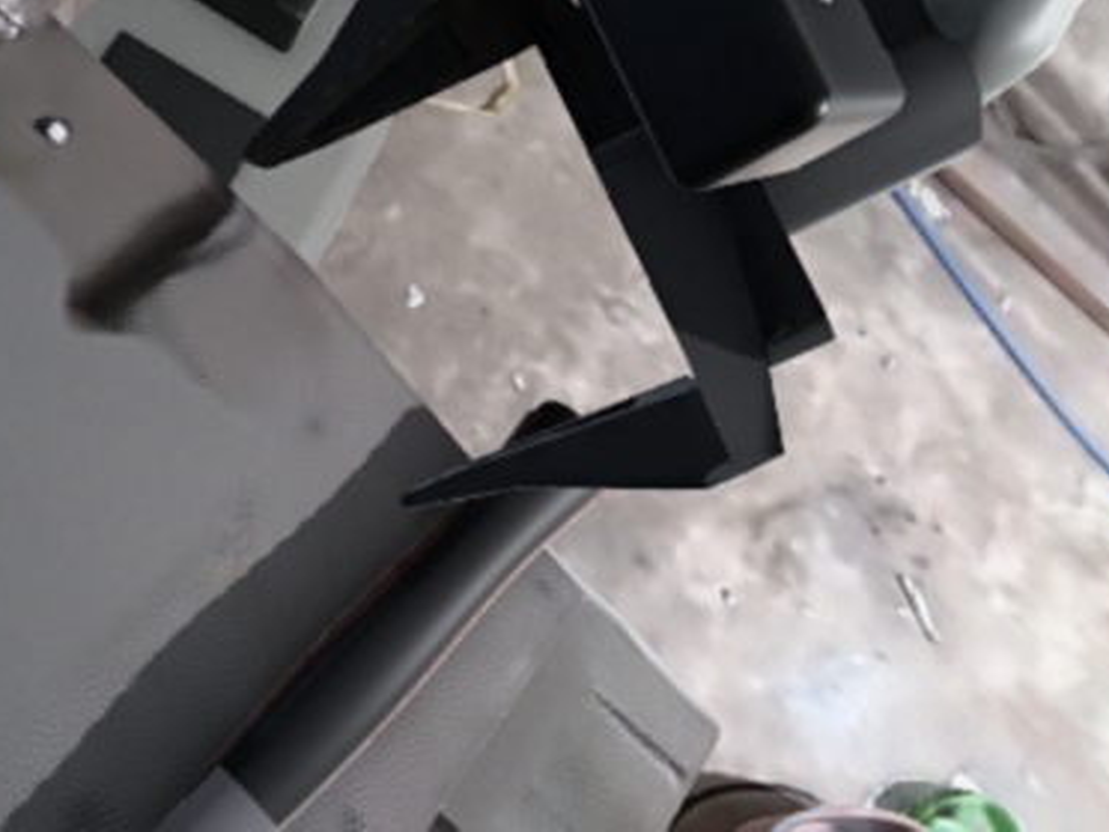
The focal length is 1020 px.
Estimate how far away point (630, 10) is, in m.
0.13
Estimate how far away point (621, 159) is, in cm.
20.2
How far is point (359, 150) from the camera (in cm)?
130.2
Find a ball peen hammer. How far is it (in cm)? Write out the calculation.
Position in the image: (269, 770)
Edges: (339, 620), (414, 694)
Size in pixels = √((414 − 339)² + (694 − 620)²) = 105 px
Actual size ≈ 3.3 cm
Distance = focal length × actual size ÷ size in pixels = 1020 × 3.3 ÷ 105 = 32.1 cm
